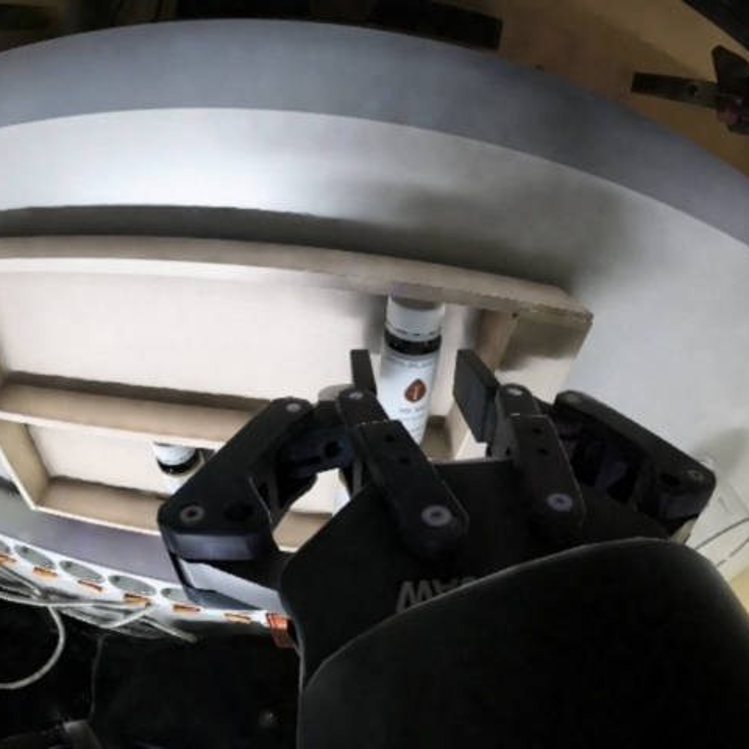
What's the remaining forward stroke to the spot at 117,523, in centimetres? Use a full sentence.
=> Ignoring sideways offset, the spot at 117,523 is ahead of the fingertips along the tool axis by 1.8 cm.
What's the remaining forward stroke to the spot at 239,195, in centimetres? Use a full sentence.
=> Ignoring sideways offset, the spot at 239,195 is ahead of the fingertips along the tool axis by 0.5 cm.
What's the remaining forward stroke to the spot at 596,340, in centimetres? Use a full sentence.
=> Ignoring sideways offset, the spot at 596,340 is ahead of the fingertips along the tool axis by 2.2 cm.
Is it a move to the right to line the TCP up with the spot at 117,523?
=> No
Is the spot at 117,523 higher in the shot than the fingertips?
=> No.
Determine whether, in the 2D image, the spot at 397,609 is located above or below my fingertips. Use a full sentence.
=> The spot at 397,609 appears below the fingertips in the 2D image.
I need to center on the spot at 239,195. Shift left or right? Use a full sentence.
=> In this image, the spot at 239,195 sits on the gripper's left.
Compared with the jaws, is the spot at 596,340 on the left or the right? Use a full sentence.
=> From the hand's current position, the spot at 596,340 is to the right.
